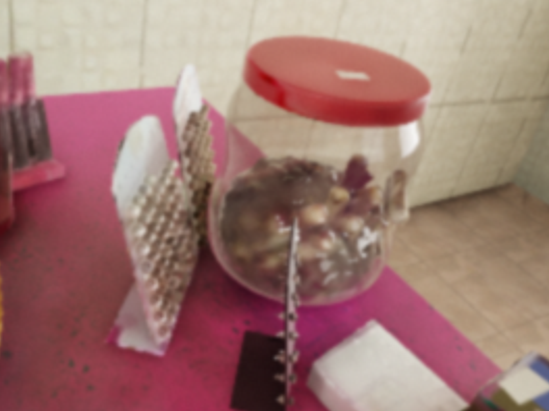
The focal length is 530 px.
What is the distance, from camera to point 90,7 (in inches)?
48.72

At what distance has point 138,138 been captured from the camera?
0.971 feet

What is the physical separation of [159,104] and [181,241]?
292 mm

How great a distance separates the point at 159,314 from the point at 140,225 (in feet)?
0.206

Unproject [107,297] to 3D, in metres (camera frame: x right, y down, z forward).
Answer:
(-0.113, 0.061, 0.352)

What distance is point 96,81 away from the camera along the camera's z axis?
4.431 feet

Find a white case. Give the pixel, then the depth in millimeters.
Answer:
(371, 364), 321 millimeters

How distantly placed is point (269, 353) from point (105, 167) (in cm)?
24.6

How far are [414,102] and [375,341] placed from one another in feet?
0.479

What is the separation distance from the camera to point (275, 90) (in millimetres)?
302

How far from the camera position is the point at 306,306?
381 mm

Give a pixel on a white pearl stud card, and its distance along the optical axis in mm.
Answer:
[167, 268], 336 mm

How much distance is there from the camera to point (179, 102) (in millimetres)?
353

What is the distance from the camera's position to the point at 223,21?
145.4cm

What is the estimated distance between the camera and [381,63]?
0.357 m

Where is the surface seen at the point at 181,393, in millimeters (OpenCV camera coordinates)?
(-53, 105, 305)
